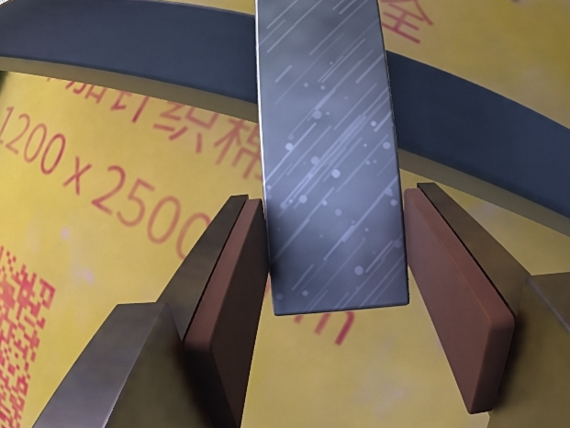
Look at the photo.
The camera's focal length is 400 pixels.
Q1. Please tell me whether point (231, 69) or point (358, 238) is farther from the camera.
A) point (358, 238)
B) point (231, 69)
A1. B

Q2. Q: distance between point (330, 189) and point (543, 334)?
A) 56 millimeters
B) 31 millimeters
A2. A

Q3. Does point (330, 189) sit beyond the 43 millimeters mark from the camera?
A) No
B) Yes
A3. B

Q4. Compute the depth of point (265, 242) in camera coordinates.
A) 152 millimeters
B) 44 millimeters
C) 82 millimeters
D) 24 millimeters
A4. C

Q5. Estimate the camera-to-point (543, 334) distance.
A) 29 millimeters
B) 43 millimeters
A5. A

